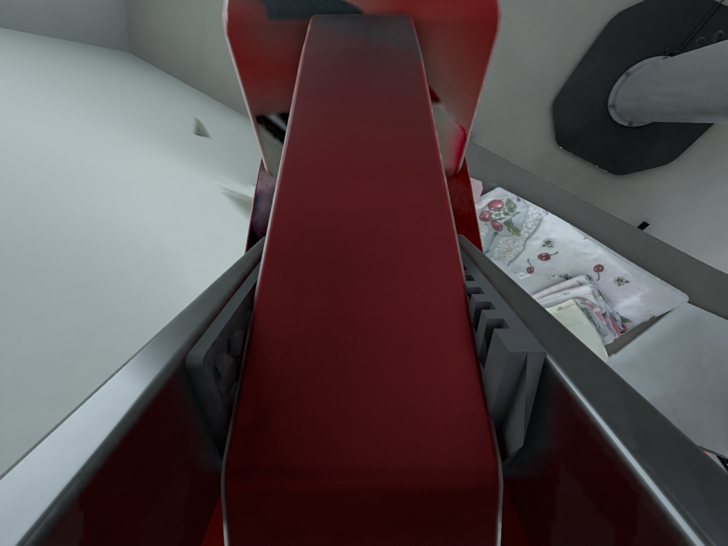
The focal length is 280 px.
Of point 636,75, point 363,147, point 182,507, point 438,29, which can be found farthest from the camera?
point 636,75

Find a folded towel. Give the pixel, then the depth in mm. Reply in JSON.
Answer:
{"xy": [583, 279], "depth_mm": 547}

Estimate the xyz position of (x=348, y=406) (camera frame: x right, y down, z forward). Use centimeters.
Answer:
(-0.2, 1.7, 3.6)

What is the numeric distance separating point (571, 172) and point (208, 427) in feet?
5.139

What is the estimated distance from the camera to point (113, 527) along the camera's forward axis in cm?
2.2

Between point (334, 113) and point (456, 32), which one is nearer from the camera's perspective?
point (334, 113)

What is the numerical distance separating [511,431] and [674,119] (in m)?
1.224

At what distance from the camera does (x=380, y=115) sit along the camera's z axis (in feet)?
0.208

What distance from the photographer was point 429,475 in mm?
33

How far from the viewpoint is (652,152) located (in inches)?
42.70

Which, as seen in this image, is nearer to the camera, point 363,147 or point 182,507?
point 182,507

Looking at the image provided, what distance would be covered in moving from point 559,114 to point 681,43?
1.173 ft

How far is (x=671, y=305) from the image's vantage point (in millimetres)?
535

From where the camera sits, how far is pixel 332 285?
0.044 metres

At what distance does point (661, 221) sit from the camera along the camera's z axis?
1196mm

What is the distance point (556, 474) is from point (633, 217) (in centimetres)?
167.6

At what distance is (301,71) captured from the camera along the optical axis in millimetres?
72

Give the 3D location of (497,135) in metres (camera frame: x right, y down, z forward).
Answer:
(0.593, -0.608, 1.247)
